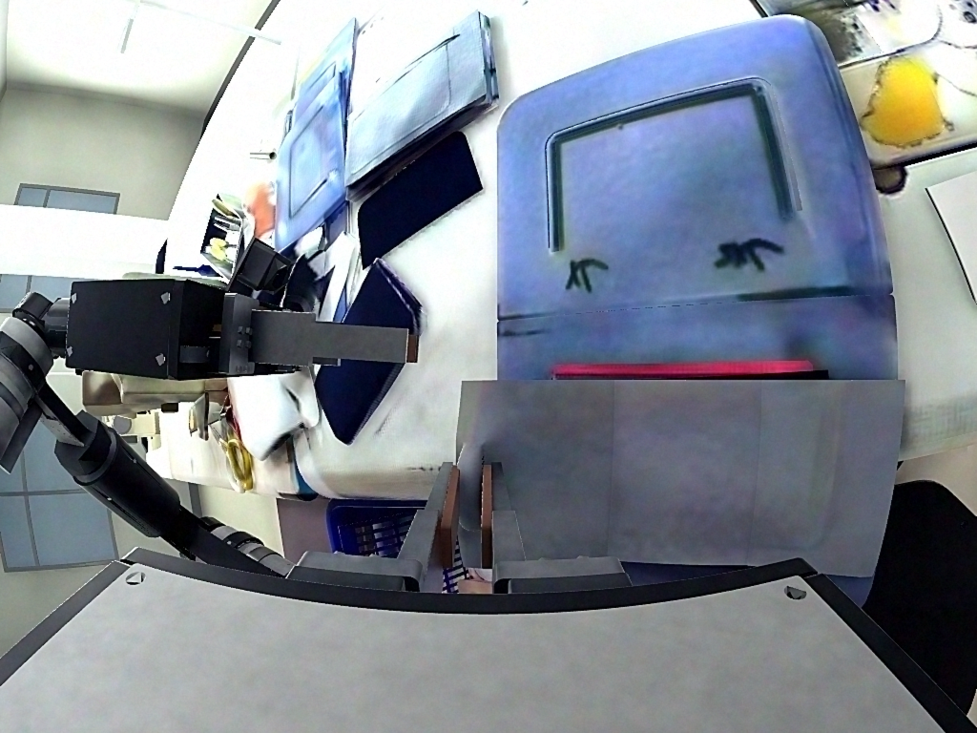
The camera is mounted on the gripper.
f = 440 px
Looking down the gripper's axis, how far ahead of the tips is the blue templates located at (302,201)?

~29.3 centimeters.

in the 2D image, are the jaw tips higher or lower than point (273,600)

Higher.

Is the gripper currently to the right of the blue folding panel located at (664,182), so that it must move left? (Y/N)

N.

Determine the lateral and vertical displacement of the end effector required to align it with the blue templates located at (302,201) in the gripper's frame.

19.2 centimeters to the left; 17.2 centimeters up.

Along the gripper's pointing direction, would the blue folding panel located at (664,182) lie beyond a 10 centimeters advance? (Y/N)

N.

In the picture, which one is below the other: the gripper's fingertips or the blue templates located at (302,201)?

The gripper's fingertips.

